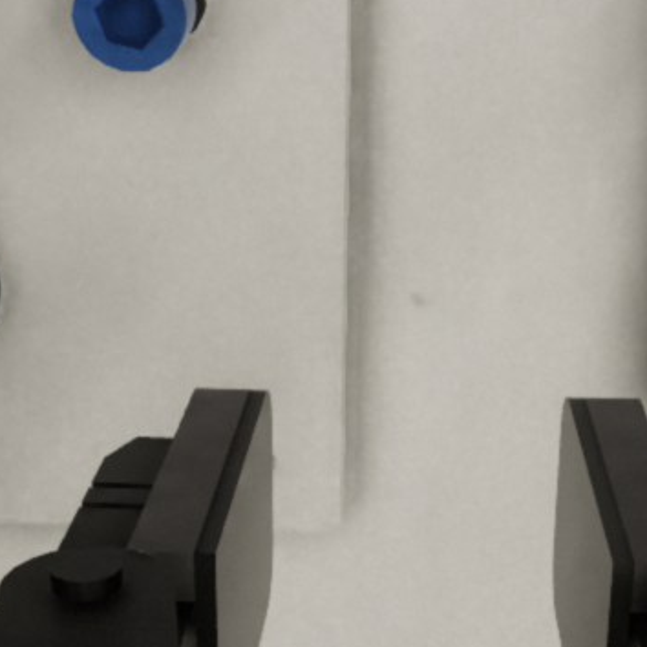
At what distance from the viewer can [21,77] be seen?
21.4 cm

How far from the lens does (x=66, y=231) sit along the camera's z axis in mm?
220

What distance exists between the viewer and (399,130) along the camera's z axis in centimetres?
22.2

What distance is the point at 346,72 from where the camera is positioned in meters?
0.212

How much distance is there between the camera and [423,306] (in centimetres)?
23.0

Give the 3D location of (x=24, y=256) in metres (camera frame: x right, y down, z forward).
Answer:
(-0.039, -0.009, 0.221)

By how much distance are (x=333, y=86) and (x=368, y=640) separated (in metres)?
0.083

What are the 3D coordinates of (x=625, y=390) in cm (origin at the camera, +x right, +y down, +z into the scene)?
(4.2, 0.9, 23.2)

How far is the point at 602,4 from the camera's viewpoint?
0.708ft

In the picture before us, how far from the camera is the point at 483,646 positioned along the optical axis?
245mm

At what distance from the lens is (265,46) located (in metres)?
0.211

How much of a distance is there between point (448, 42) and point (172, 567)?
0.113 m
